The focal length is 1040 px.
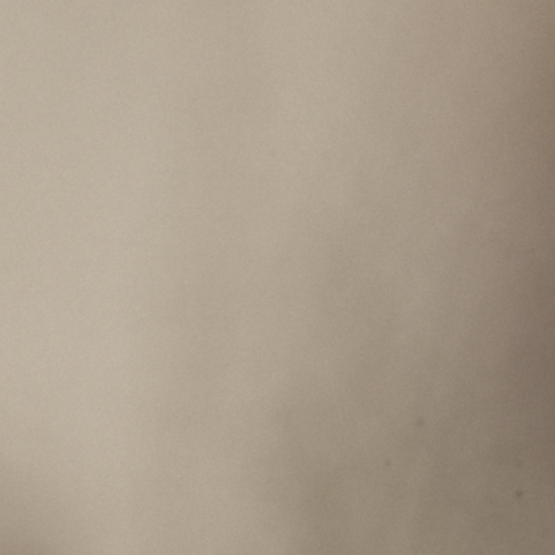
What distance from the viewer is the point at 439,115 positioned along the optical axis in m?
0.196

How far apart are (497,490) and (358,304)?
4.6 cm

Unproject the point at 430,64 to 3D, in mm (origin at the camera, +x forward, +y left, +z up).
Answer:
(196, -29, 39)

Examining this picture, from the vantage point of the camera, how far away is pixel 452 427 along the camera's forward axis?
20.0 cm

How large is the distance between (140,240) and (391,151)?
51mm

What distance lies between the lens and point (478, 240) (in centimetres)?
19.7

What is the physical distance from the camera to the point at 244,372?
201mm

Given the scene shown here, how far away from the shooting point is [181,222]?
0.200 meters

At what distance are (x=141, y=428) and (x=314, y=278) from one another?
0.045 meters

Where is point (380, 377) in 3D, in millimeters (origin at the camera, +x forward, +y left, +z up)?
(200, -20, -19)

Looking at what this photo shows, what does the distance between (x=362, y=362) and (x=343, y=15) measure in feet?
0.213

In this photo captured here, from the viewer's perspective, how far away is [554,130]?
195 mm

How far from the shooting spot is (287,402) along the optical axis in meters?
0.201

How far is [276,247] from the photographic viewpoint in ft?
0.655

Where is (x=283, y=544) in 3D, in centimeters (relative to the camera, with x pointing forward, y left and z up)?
(20.3, -0.1, -5.3)

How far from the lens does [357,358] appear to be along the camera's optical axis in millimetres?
200
